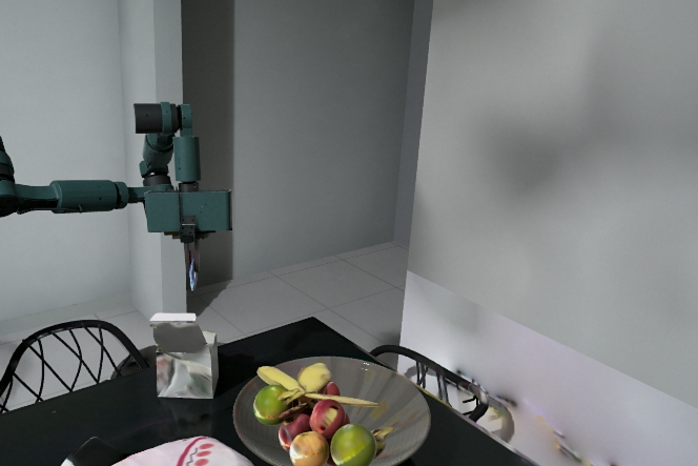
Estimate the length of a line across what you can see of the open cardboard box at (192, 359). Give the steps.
Physical span: about 12.1 cm
Opposite edges: (156, 361), (217, 359)
Apparent span = sqrt((217 - 156)^2 + (361 - 359)^2) = 61 px
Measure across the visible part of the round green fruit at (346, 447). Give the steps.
Physical span: about 7.6 cm
Opposite edges: (330, 447), (376, 447)
Apparent span = 376 - 330 = 46 px
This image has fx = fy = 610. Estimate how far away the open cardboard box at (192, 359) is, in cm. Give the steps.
Depth = focal length * physical span / apparent span = 610 * 12.1 / 61 = 121.0 cm
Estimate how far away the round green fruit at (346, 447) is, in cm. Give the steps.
Depth = focal length * physical span / apparent span = 610 * 7.6 / 46 = 100.8 cm
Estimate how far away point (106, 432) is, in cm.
112.1
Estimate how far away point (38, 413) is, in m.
1.16
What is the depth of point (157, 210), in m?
1.12
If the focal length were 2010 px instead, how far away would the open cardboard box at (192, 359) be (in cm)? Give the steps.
Depth = focal length * physical span / apparent span = 2010 * 12.1 / 61 = 398.7 cm
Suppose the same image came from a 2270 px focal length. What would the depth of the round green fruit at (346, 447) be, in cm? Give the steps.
Depth = focal length * physical span / apparent span = 2270 * 7.6 / 46 = 375.0 cm
